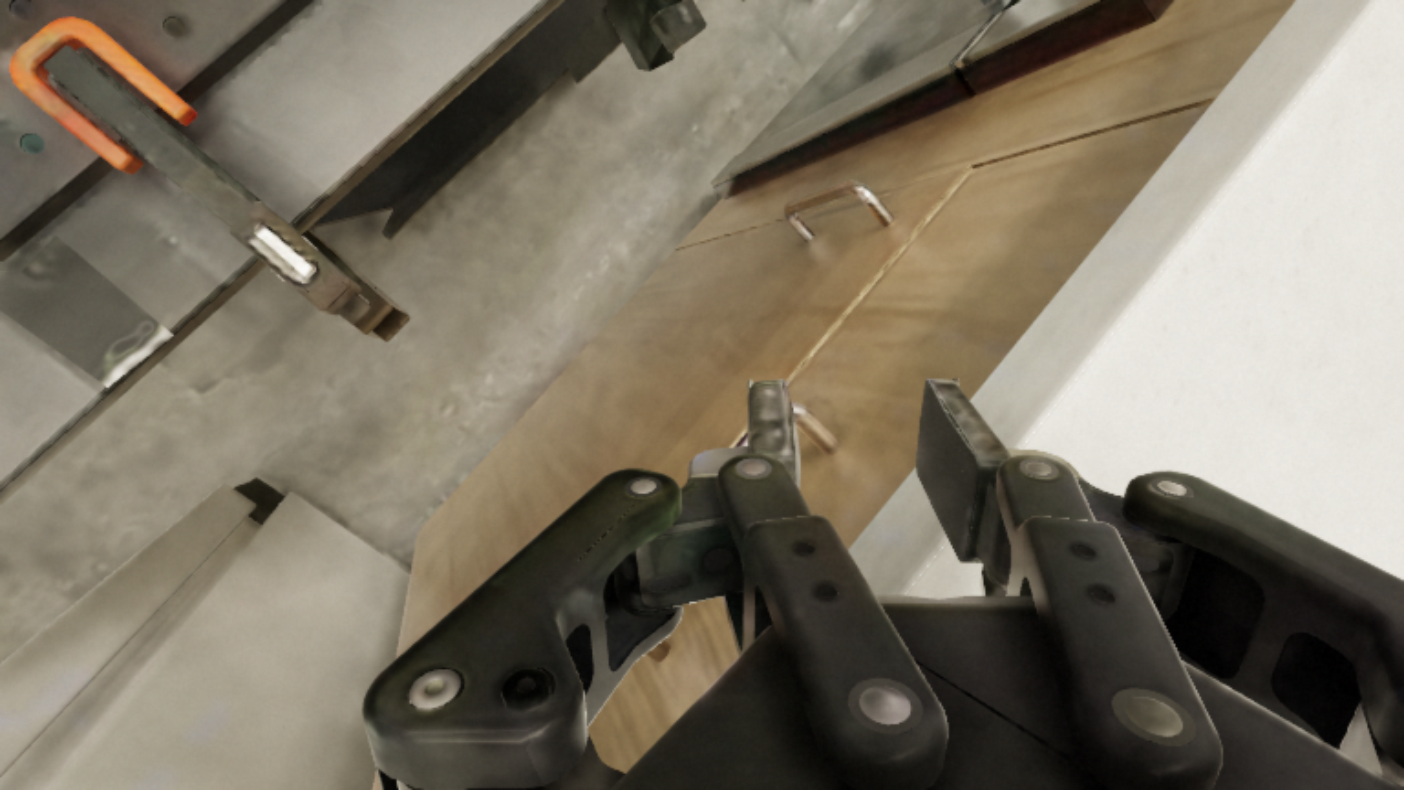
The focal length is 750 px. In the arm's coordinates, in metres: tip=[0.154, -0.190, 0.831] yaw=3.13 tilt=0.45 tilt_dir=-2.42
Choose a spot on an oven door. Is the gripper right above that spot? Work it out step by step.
Oven door: pixel (878, 99)
Spot straight below the gripper: (523, 330)
Error right in the image ≈ 0.213 m
Error up in the image ≈ 0.177 m
Image right, in the arm's axes = (cos(yaw), sin(yaw)) = (cos(3.13), sin(3.13)) = (-1.000, 0.012)
Image up, in the arm's axes = (-sin(yaw), cos(yaw)) = (-0.012, -1.000)
Move = error right × image right + error up × image up = 0.213 × (-1.000, 0.012) + 0.177 × (-0.012, -1.000) = (-0.215, -0.174) m
New position = tip + move = (0.154, -0.190) + (-0.215, -0.174) = (-0.061, -0.364) m
Distance to move = √((-0.215)² + (-0.174)²) = 0.277 m
Lined up (within 0.02 m)? 0.277 ≥ 0.02, so no
